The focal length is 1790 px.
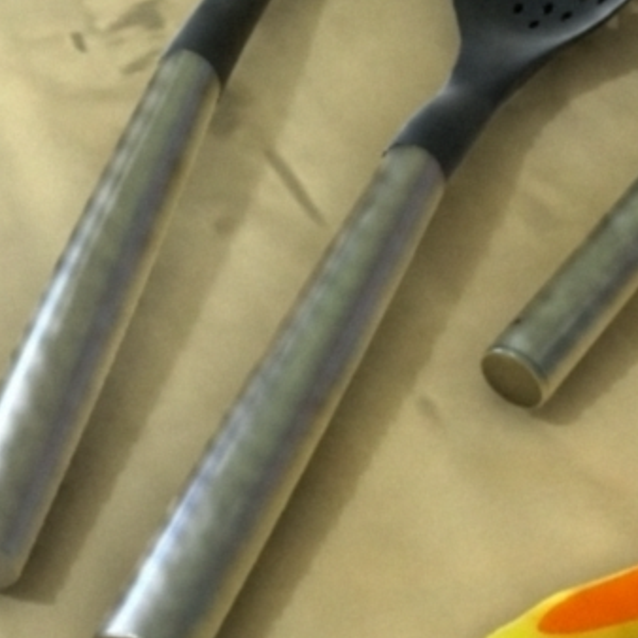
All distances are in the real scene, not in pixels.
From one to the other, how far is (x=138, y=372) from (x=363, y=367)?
0.05 metres

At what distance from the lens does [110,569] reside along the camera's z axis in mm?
380

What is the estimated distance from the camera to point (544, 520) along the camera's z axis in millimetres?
397

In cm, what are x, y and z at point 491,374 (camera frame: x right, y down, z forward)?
(4.1, 1.3, 41.9)

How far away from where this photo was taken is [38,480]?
373 mm

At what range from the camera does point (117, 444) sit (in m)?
0.41

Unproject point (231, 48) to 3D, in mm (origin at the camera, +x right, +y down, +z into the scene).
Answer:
(-23, -72, 477)

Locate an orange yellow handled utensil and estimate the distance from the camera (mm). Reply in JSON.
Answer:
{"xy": [554, 631], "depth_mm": 343}

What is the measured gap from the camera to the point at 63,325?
0.40m

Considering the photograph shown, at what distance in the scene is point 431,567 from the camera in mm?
385

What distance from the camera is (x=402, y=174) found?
17.16 inches

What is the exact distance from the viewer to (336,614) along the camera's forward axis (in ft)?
1.23
